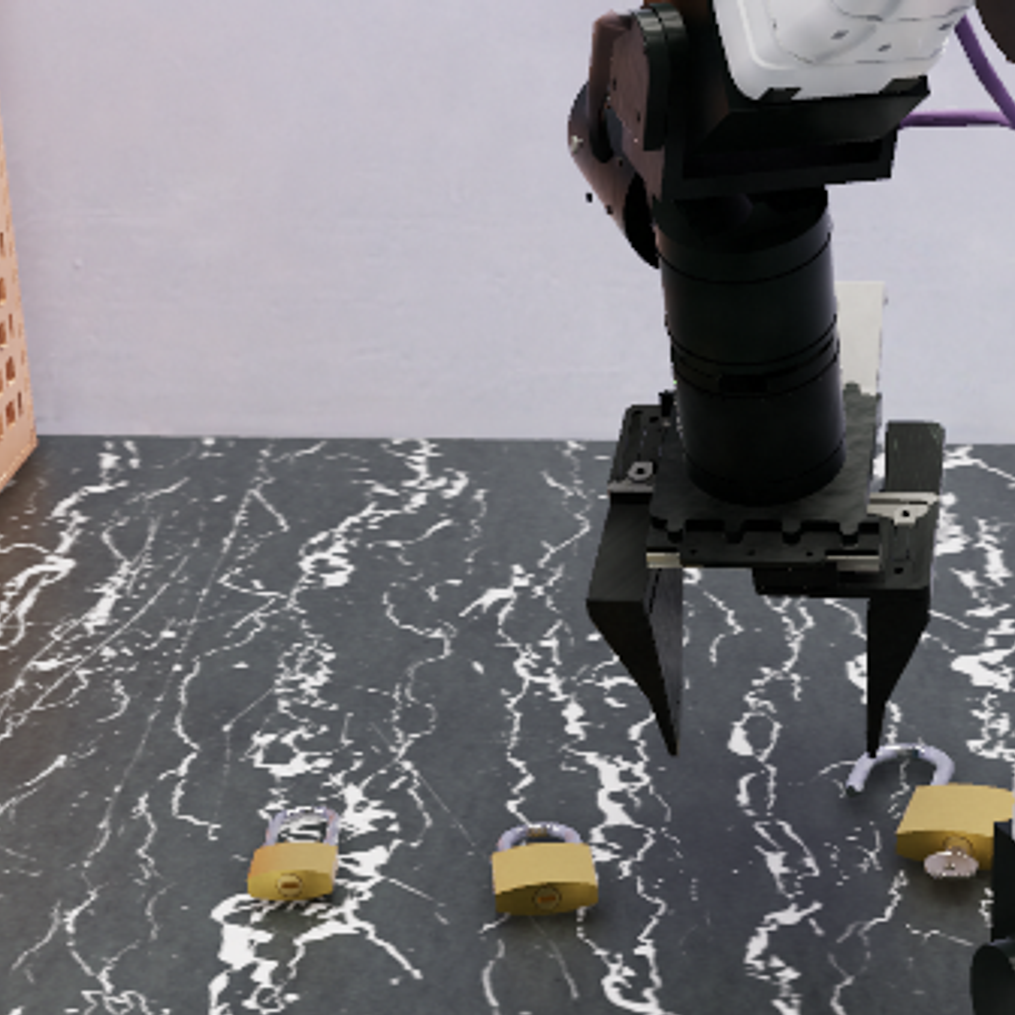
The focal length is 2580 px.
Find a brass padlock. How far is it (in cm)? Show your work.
Pixel: (569, 880)
Edge pixels: (493, 868), (595, 868)
Apparent span = 595 - 493 = 102 px
Real span ≈ 3.7 cm
Depth = focal length · real span / apparent span = 2580 · 3.7 / 102 = 93.6 cm
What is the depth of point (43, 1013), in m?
0.865
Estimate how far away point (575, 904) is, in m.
0.928
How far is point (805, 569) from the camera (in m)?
0.874
